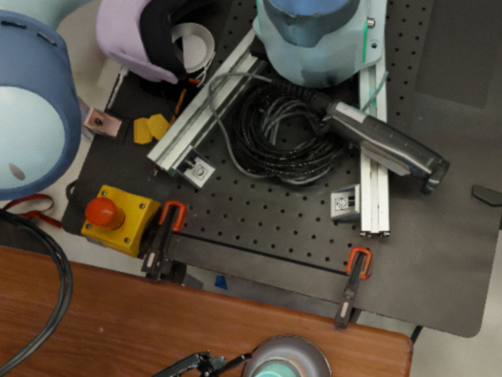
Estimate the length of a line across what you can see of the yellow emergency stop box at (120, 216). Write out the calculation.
True span ≈ 7.8 cm
Edge pixels: (110, 248), (129, 192)
Apparent span = √((129 − 110)² + (248 − 192)²) = 59 px
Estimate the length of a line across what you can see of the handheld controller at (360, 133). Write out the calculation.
True span ≈ 26.7 cm
Edge pixels: (271, 83), (441, 179)
Apparent span = √((441 − 271)² + (179 − 83)²) = 195 px
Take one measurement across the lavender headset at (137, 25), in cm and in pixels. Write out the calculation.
True span ≈ 16.2 cm
Edge pixels: (96, 20), (210, 34)
Apparent span = √((210 − 96)² + (34 − 20)²) = 115 px
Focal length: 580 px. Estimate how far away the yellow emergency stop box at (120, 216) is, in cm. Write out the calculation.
Distance from the camera = focal length × true span / apparent span = 580 × 7.8 / 59 = 76.7 cm
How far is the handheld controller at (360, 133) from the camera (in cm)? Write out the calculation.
Distance from the camera = focal length × true span / apparent span = 580 × 26.7 / 195 = 79.4 cm
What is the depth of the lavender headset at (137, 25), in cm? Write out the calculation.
Distance from the camera = focal length × true span / apparent span = 580 × 16.2 / 115 = 81.7 cm
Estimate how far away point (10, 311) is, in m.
0.777
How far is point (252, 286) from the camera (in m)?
1.536
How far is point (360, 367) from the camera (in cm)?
74.4
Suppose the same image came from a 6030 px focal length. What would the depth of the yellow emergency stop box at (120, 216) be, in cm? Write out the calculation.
Distance from the camera = focal length × true span / apparent span = 6030 × 7.8 / 59 = 797.2 cm
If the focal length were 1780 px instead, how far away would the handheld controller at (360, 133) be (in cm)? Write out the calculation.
Distance from the camera = focal length × true span / apparent span = 1780 × 26.7 / 195 = 243.7 cm
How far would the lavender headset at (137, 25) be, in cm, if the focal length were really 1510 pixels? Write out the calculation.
Distance from the camera = focal length × true span / apparent span = 1510 × 16.2 / 115 = 212.7 cm
